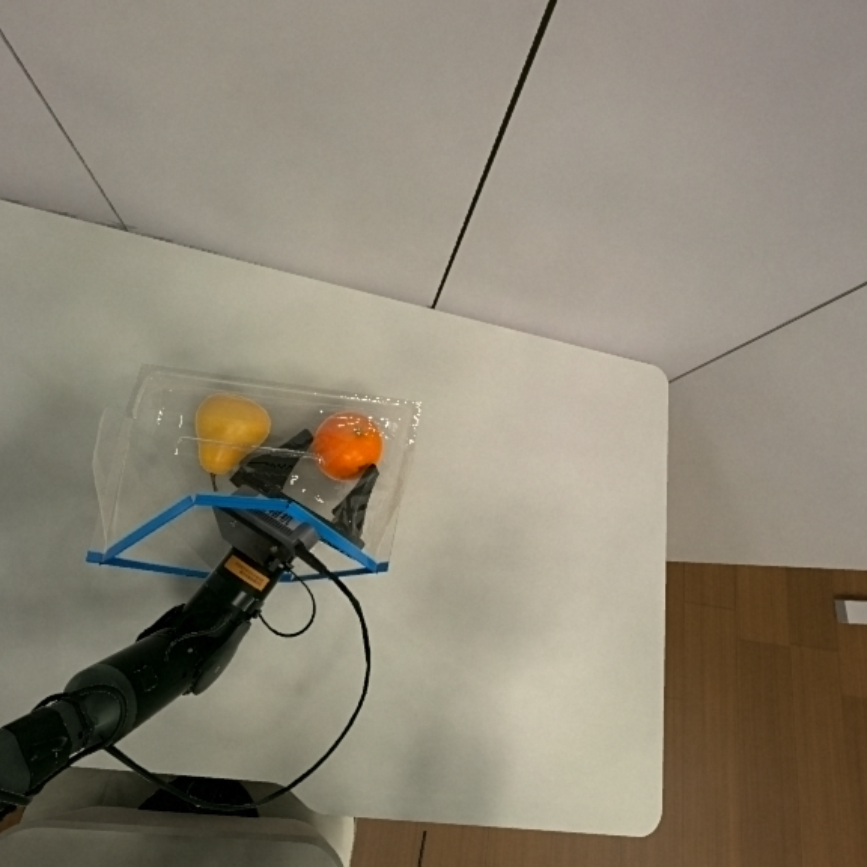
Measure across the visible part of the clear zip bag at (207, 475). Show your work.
Actual size ≈ 26.3 cm
Opposite edges: (93, 460), (400, 502)
Apparent size = √((400 - 93)² + (502 - 460)²) = 310 px
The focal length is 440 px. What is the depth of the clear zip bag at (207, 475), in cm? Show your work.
Depth = focal length · actual size / apparent size = 440 · 26.3 / 310 = 37.3 cm
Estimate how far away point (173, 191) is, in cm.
48.5
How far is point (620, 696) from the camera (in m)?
0.540
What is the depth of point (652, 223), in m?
0.421
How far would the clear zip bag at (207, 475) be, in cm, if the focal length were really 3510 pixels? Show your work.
Depth = focal length · actual size / apparent size = 3510 · 26.3 / 310 = 297.8 cm
